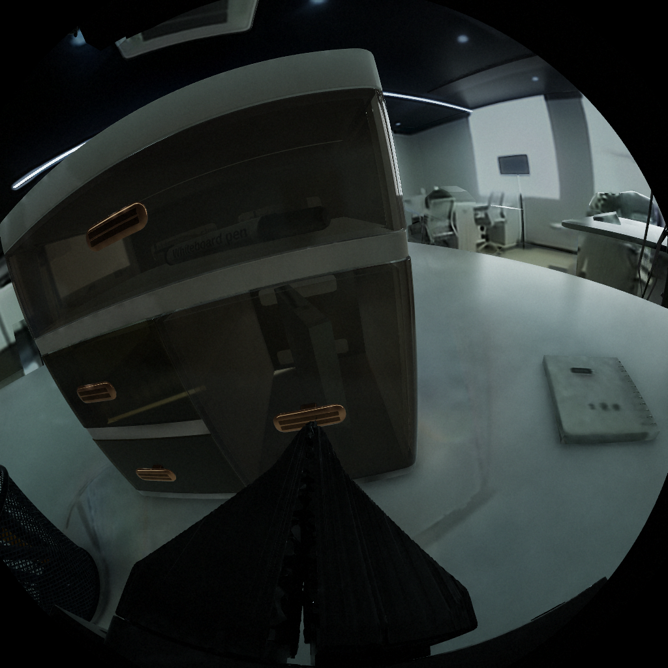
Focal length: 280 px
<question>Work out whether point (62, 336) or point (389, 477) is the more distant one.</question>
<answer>Point (389, 477).</answer>
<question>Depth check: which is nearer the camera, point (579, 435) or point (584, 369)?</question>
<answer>Point (579, 435).</answer>
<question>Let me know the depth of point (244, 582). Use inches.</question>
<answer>Approx. 0.9 in.</answer>
